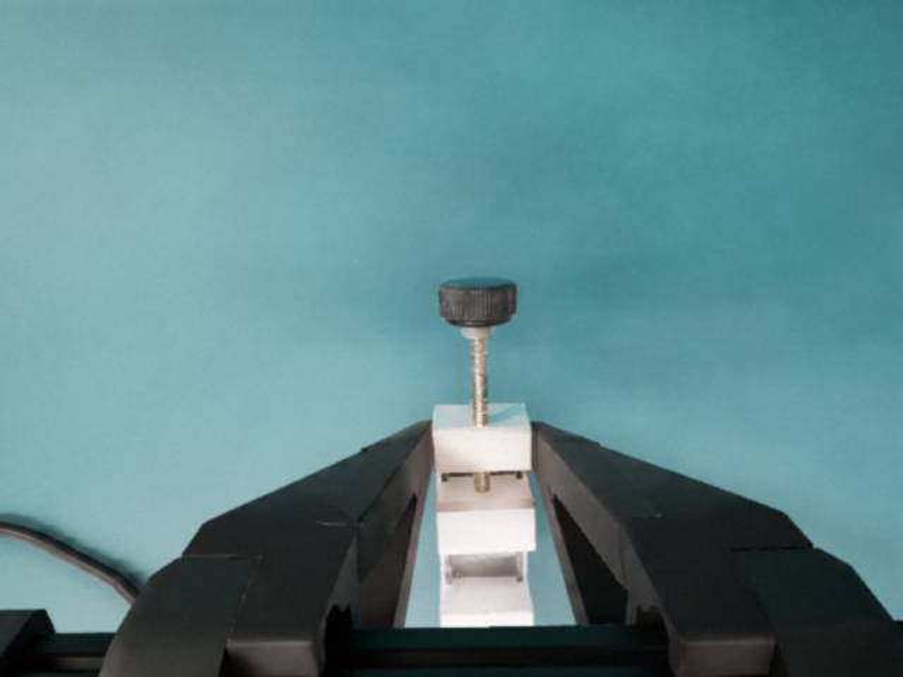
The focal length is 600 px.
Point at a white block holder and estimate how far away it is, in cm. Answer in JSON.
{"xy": [467, 526], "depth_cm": 15.1}
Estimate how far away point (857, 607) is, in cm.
7.3
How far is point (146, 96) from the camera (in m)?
0.22
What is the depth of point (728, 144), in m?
0.20
